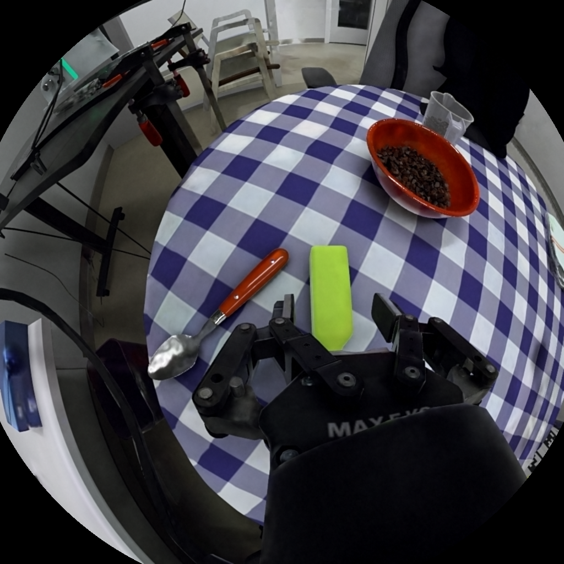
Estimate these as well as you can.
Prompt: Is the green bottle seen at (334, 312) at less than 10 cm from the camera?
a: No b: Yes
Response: a

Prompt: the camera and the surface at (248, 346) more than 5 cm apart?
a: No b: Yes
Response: b

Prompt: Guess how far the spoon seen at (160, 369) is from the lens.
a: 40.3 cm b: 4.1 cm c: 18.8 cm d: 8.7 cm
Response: c

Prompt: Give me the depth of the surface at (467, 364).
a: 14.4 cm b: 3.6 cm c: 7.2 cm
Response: c

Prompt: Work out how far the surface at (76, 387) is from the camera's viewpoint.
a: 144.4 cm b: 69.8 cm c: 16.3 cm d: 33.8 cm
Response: b

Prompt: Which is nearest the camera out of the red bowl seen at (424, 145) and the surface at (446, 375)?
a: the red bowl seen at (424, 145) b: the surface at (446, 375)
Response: b

